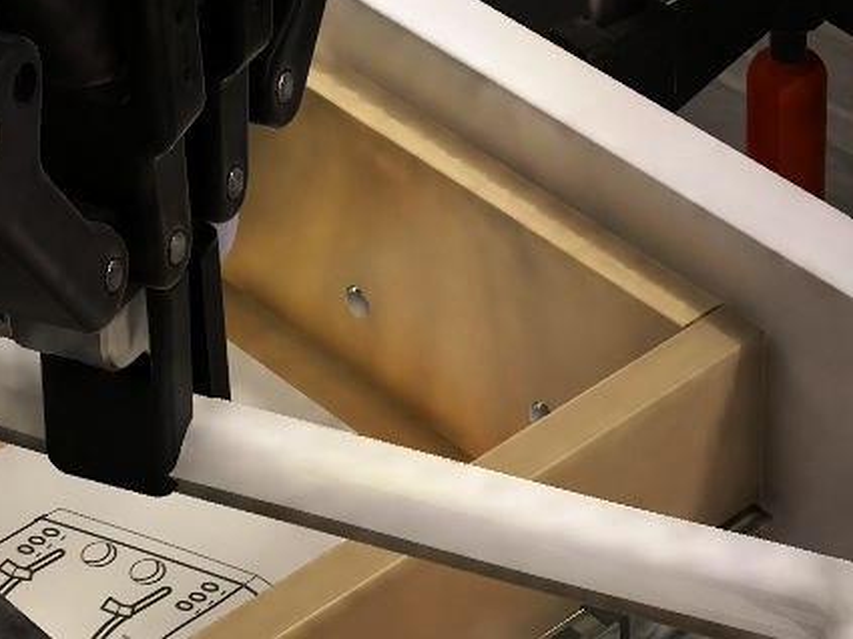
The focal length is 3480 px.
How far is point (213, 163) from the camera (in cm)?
48.9
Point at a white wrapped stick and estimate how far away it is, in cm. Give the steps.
Location: (562, 547)
Edge pixels: (504, 582), (530, 480)
Apparent size = √((530 - 504)² + (582 - 480)²) = 105 px
Real size ≈ 1.5 cm
Depth = focal length × real size / apparent size = 3480 × 1.5 / 105 = 49.7 cm
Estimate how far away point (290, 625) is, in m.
0.658
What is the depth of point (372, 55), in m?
0.788
